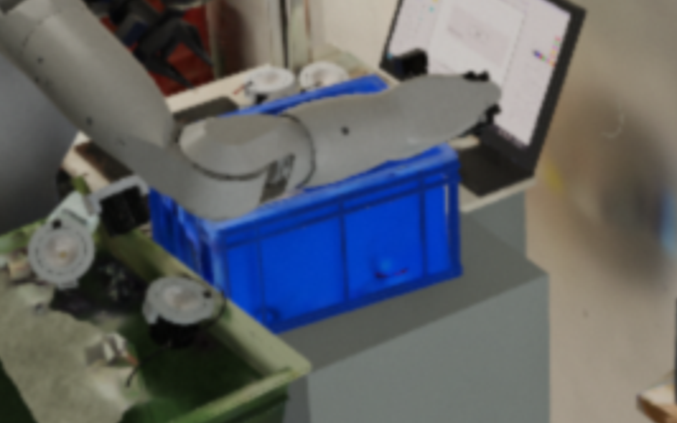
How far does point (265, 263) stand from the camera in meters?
2.94

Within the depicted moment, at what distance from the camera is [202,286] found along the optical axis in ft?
8.75

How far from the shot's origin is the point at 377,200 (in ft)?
9.76

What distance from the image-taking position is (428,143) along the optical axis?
2.62m

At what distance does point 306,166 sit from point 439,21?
91.0 cm

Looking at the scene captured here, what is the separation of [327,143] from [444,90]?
0.22 m

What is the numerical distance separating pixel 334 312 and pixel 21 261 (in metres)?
0.49

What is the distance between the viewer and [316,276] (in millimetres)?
2996

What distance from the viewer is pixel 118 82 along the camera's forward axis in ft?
8.10

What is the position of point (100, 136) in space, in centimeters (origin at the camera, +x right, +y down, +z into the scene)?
(-28.7, -9.1, 247.0)

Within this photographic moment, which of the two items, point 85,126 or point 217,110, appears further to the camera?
point 217,110

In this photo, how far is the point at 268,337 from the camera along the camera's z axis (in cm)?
258.4

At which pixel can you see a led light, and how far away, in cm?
[171, 317], 260.1 cm

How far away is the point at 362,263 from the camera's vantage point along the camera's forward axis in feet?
9.91

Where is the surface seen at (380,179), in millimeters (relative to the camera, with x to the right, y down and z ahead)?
(61, -46, 2944)

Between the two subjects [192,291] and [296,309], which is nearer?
[192,291]

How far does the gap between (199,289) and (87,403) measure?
0.24 meters
